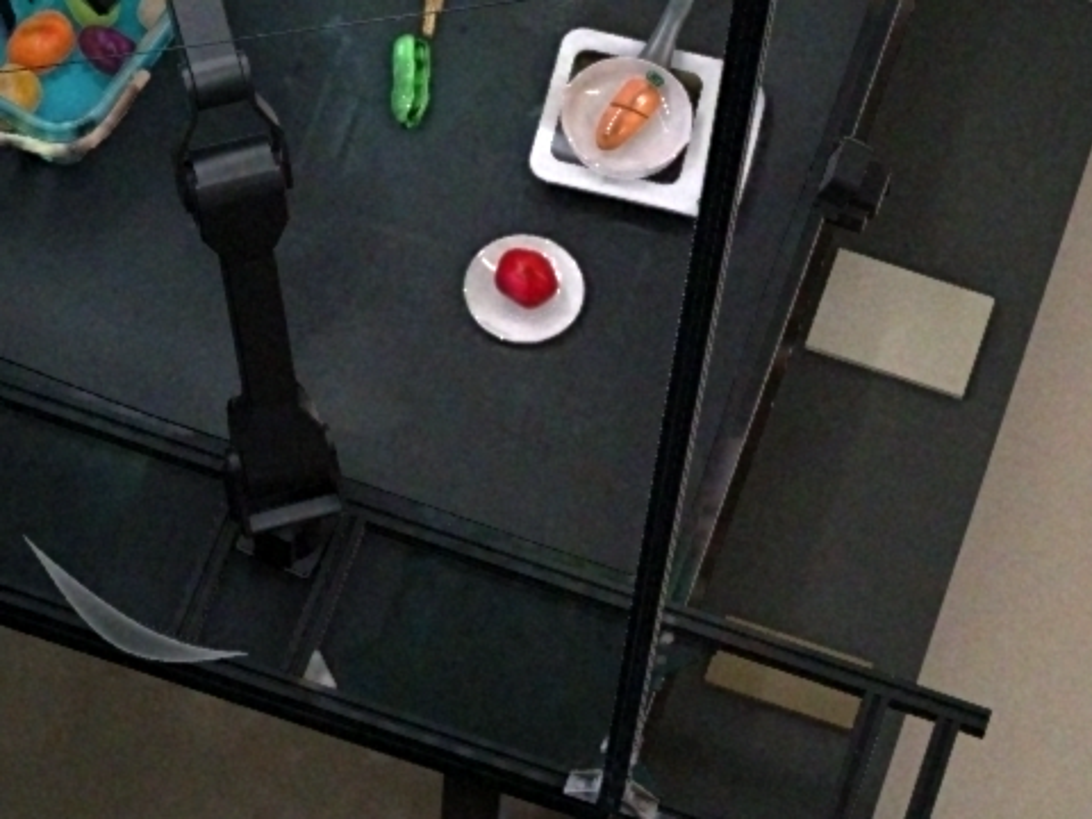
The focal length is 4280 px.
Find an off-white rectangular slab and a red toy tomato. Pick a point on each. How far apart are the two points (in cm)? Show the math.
Off-white rectangular slab: pixel (938, 349), depth ≈ 371.6 cm
Red toy tomato: pixel (522, 265), depth ≈ 352.3 cm
Gap in the image plane ≈ 35.9 cm
Depth gap = 371.6 - 352.3 = 19.3 cm
Distance = sqrt(gap in the image plane^2 + depth gap^2) = sqrt(35.9^2 + 19.3^2) = 40.8 cm
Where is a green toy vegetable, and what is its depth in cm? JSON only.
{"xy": [399, 92], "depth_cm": 362.0}
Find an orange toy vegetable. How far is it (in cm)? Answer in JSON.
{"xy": [638, 96], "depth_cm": 357.7}
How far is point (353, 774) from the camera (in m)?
4.179
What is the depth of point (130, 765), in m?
4.163
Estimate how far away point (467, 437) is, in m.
3.507
